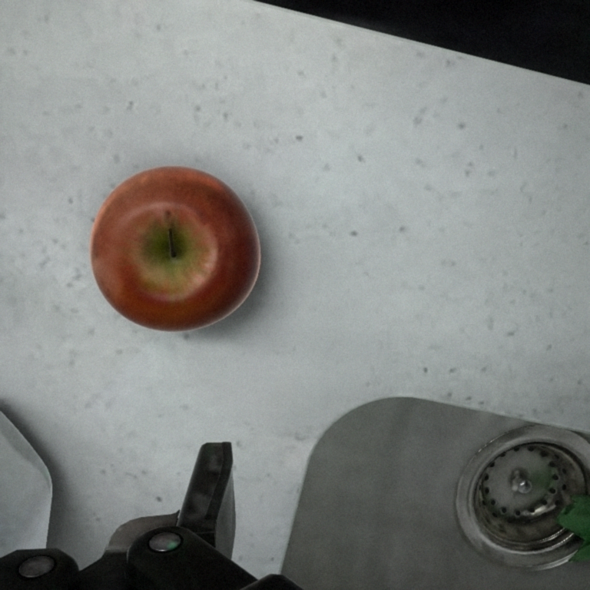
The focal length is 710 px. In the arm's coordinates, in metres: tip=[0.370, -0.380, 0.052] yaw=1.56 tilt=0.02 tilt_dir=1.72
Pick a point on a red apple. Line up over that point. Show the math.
Red apple: at (168, 281)
Where the gripper would land: (349, 304)
Error right in the picture ≈ -0.071 m
Error up in the picture ≈ 0.022 m
Picture right, in the arm's axes = (cos(yaw), sin(yaw)) = (cos(1.56), sin(1.56)) = (0.011, 1.000)
Picture up, in the arm's axes = (-sin(yaw), cos(yaw)) = (-1.000, 0.011)
Move = error right × picture right + error up × picture up = -0.071 × (0.011, 1.000) + 0.022 × (-1.000, 0.011) = (-0.023, -0.071) m
New position = tip + move = (0.370, -0.380) + (-0.023, -0.071) = (0.347, -0.451) m
Distance to move = √((-0.023)² + (-0.071)²) = 0.075 m
Lined up already (within 0.02 m)? 0.075 ≥ 0.02, so no
